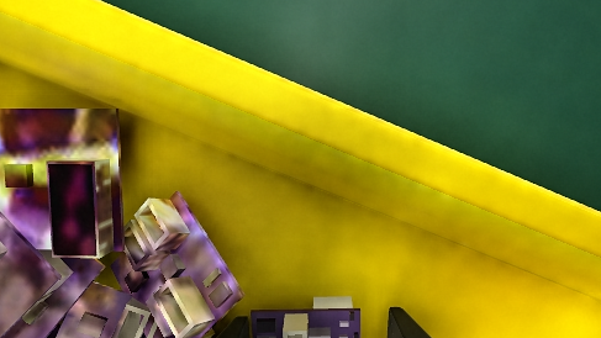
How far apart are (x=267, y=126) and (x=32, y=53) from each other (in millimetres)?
45

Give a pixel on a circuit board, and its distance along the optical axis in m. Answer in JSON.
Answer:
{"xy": [66, 210], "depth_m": 0.082}

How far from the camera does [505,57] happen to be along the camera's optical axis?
91 millimetres

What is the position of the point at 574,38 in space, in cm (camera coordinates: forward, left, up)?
(8.9, -5.9, 2.8)

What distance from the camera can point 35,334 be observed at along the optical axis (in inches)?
3.72

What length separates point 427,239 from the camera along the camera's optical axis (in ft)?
0.33

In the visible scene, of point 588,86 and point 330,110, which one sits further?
point 588,86

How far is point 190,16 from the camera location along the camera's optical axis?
3.59 inches

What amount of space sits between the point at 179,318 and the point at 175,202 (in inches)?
0.97

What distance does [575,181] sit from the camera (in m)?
0.10

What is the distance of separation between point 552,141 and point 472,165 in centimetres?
4.2

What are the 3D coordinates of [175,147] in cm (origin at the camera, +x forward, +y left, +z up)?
(9.8, 2.8, 0.5)

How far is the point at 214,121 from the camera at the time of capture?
0.08m

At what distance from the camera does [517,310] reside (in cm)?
10.7

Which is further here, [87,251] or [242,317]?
[242,317]

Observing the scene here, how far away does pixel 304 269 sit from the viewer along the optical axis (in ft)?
0.35

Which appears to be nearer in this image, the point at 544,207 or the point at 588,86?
the point at 544,207
